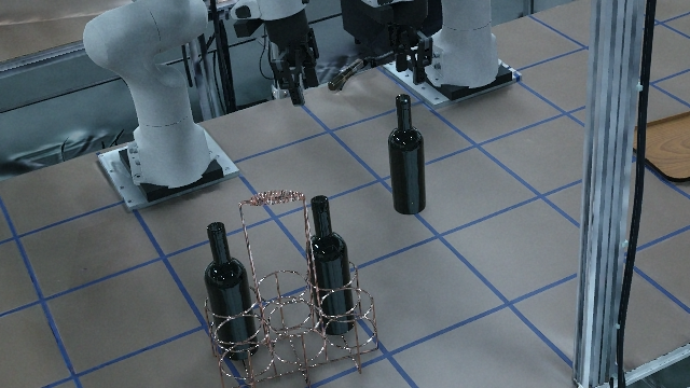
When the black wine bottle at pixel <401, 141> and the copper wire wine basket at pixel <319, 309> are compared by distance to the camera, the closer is the copper wire wine basket.
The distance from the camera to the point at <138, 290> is 195 cm.
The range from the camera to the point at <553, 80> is 249 cm.
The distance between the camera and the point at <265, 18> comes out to 178 cm.
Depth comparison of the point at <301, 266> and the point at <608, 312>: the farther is the point at <301, 266>.
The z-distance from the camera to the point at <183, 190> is 219 cm.
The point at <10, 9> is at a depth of 317 cm.
